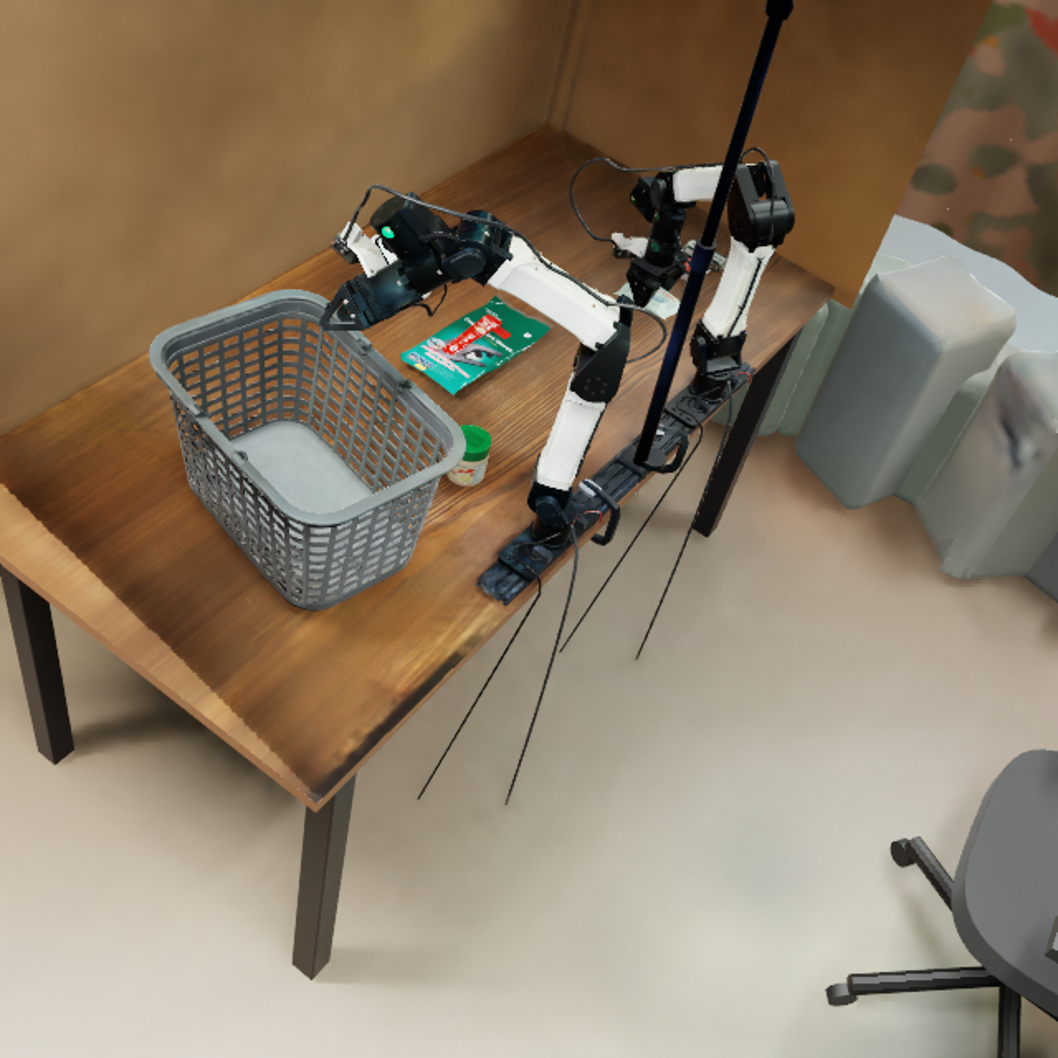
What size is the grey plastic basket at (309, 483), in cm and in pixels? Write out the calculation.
True size ≈ 47.7 cm
Edge pixels: (181, 322), (413, 553)
Apparent size = √((413 - 181)² + (553 - 322)²) = 327 px
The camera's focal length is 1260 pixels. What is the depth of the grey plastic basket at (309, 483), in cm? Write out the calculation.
Depth = focal length × true size / apparent size = 1260 × 47.7 / 327 = 183.8 cm
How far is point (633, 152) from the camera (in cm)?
283.3
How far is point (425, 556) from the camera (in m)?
2.001
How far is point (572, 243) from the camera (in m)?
2.629
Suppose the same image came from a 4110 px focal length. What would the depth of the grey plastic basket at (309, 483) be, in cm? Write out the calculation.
Depth = focal length × true size / apparent size = 4110 × 47.7 / 327 = 599.5 cm
